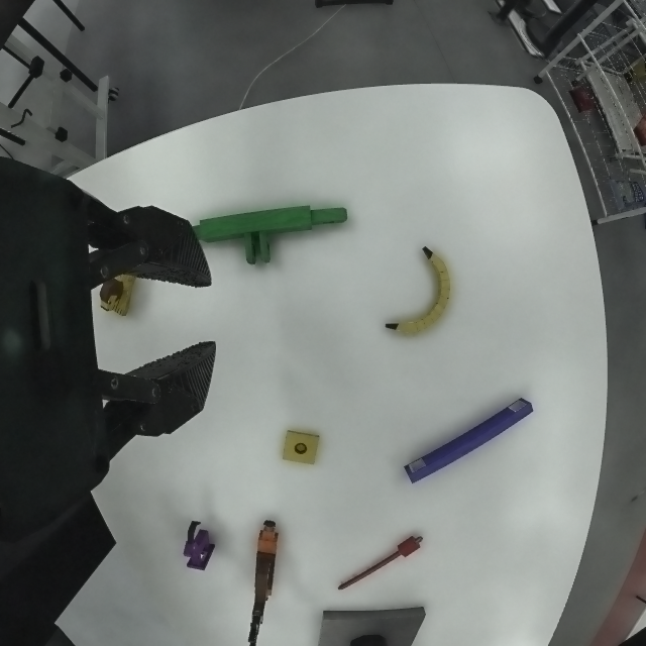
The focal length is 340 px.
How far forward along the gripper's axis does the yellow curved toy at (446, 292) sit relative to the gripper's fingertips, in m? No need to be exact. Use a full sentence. Measured along the approach axis, the fingertips are short of the yellow curved toy at (446, 292) by 0.08 meters.
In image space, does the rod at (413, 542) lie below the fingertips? Yes.
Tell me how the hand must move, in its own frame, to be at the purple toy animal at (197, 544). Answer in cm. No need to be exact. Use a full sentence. Measured from the fingertips in the gripper's frame, the purple toy animal at (197, 544) lies 5 centimeters to the left, 22 centimeters down and 3 centimeters forward.
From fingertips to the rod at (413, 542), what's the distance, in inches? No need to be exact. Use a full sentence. The distance separating the rod at (413, 542) from the fingertips is 11 inches.
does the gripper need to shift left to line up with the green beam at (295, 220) no
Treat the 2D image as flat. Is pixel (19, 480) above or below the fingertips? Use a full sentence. Pixel (19, 480) appears below the fingertips in the 2D image.
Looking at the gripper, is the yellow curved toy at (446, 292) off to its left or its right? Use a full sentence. Aligning the TCP with the yellow curved toy at (446, 292) requires a shift to the right.
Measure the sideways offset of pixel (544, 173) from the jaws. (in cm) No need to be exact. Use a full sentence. To line the gripper up with pixel (544, 173), it needs to move 29 centimeters to the right.
